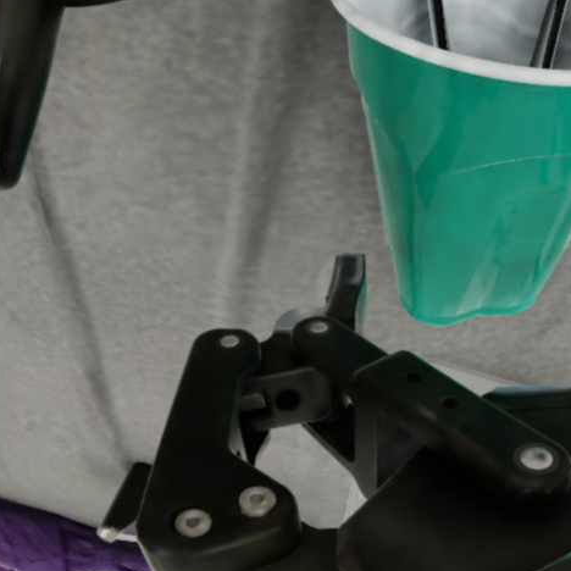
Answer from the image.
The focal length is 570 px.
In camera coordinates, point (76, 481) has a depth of 50.9 centimeters.
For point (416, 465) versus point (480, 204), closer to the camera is point (416, 465).
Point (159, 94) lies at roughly 21.9 centimeters from the camera.
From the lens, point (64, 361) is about 36.4 centimeters away.
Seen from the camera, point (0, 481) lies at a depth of 56.4 centimeters.
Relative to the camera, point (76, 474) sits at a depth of 49.6 centimeters.
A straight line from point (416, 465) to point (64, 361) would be 32.6 centimeters long.
